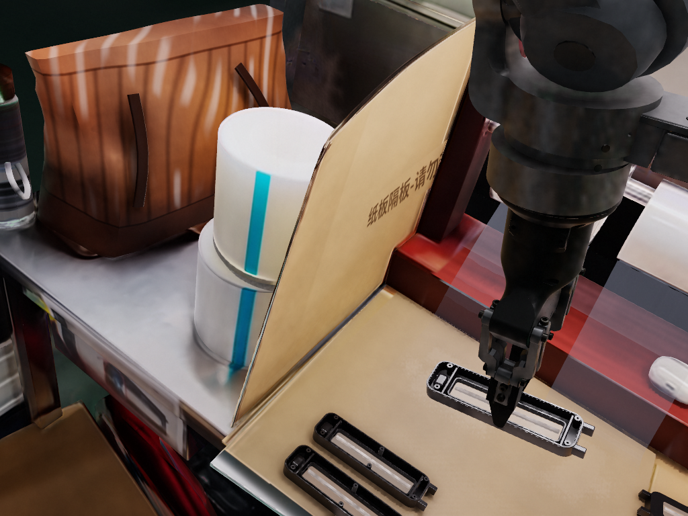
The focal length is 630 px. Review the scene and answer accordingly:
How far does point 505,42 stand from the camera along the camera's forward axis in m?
0.325

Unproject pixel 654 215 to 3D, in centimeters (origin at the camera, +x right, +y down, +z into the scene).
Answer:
(30.2, -4.2, 61.5)

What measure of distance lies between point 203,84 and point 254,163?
0.252 m

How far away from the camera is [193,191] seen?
754 millimetres

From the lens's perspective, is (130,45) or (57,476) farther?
(57,476)

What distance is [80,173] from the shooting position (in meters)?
0.693

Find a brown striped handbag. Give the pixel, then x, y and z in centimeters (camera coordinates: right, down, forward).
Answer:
[141, 175], at (-22.0, -8.9, 68.5)

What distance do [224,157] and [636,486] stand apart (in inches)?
19.90

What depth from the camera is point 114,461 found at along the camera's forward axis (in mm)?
964

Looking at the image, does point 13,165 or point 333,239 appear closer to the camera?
point 333,239

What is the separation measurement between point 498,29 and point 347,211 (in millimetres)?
258

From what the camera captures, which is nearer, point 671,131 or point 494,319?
point 671,131

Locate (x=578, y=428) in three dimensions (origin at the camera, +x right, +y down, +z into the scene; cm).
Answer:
(17.0, 12.4, 45.7)

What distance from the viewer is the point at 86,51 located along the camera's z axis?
639mm

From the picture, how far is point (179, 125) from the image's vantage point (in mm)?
716

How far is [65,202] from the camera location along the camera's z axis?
0.725 meters

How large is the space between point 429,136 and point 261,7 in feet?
1.070

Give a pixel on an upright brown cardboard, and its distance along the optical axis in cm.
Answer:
[402,130], 57.9 cm

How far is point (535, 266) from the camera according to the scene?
365 mm
